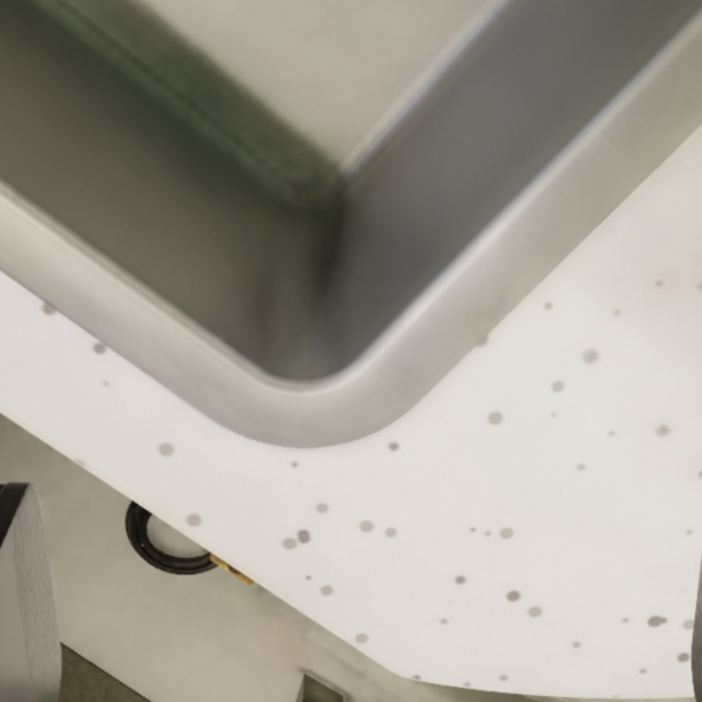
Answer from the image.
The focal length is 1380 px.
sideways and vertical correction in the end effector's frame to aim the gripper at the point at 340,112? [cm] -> left by 1.0; down by 2.0
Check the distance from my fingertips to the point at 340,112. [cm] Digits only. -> 20.8
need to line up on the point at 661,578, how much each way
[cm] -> right by 5.9; down by 10.2
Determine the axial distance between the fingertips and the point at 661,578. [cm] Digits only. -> 14.1
